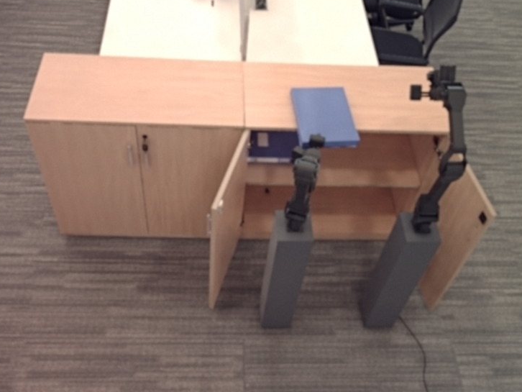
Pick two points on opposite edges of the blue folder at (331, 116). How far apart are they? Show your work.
Physical size: about 24.2 cm
Edge pixels: (294, 118), (352, 115)
Size in the image = sqrt((352 - 294)^2 + (118 - 115)^2) = 58 px
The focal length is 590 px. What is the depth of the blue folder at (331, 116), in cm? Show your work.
Distance = focal length * physical size / size in the image = 590 * 24.2 / 58 = 246.2 cm
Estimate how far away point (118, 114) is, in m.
2.435
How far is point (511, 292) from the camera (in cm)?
304.3
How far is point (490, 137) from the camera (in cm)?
375.9
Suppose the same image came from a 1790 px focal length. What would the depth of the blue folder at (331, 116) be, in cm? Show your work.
Distance = focal length * physical size / size in the image = 1790 * 24.2 / 58 = 746.9 cm
